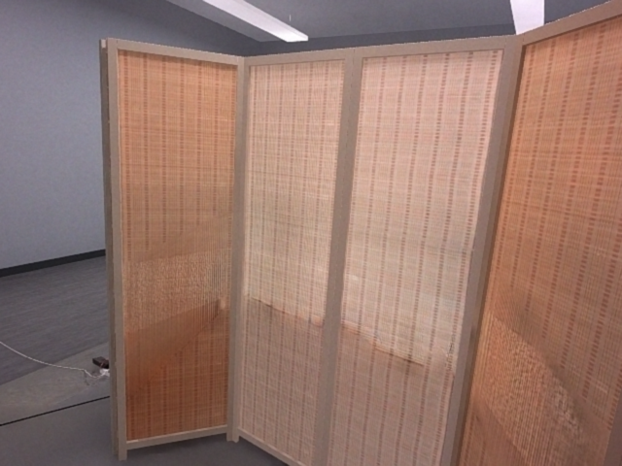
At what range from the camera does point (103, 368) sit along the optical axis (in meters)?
2.444
